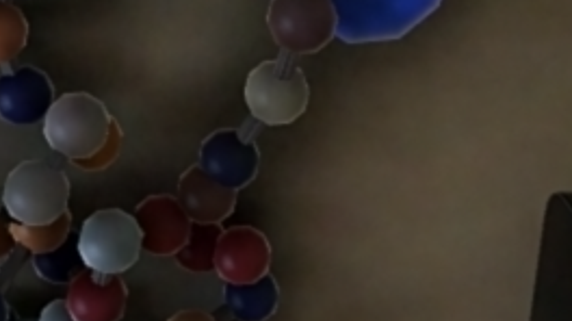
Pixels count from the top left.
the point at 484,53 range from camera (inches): 5.8
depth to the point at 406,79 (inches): 5.8
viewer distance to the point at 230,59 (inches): 5.7
